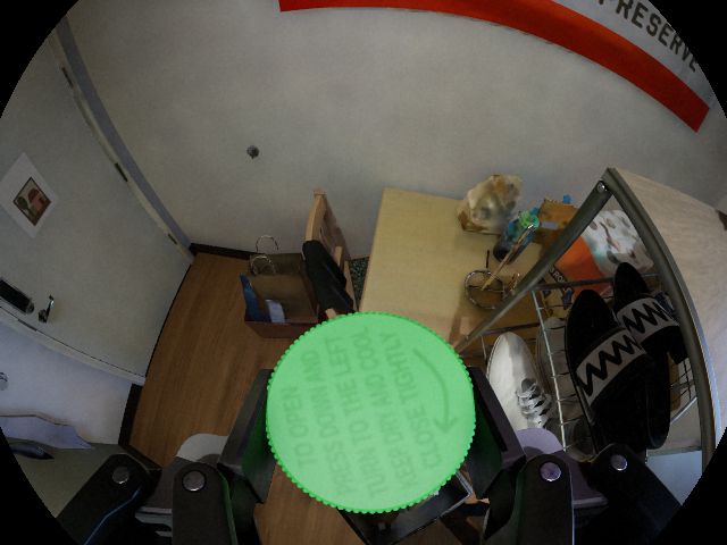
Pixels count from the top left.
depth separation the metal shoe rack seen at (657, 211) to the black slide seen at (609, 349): 9 cm
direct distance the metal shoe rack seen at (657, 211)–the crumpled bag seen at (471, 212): 74 cm
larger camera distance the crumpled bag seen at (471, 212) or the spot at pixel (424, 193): the spot at pixel (424, 193)
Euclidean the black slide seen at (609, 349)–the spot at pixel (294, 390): 35 cm
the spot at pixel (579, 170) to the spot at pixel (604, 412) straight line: 87 cm
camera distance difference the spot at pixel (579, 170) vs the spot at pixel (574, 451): 42 cm
